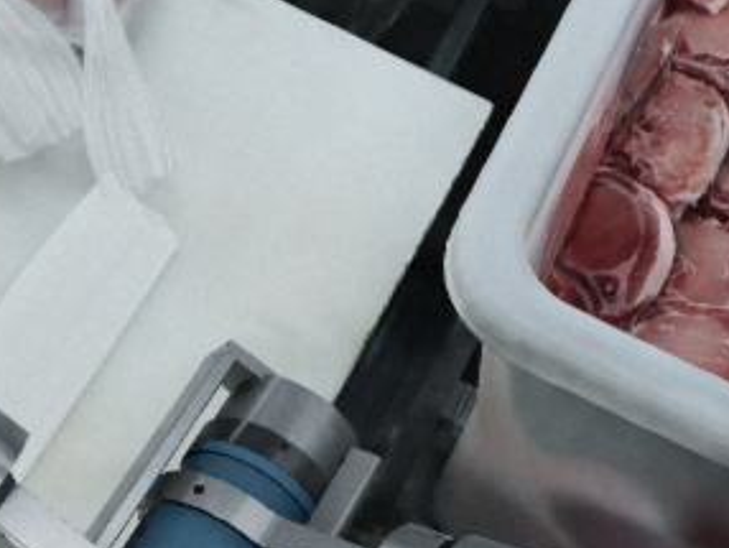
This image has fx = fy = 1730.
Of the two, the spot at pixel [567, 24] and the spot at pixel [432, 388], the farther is the spot at pixel [432, 388].
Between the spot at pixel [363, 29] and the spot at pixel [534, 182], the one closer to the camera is the spot at pixel [534, 182].
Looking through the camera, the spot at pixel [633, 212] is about 55.1 in away.
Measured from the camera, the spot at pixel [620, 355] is 40.1 in away.
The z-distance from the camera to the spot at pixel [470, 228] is 41.1 in.
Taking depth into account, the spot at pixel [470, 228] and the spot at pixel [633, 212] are 15.3 in apart.
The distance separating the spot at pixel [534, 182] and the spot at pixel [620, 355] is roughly 4.9 in.
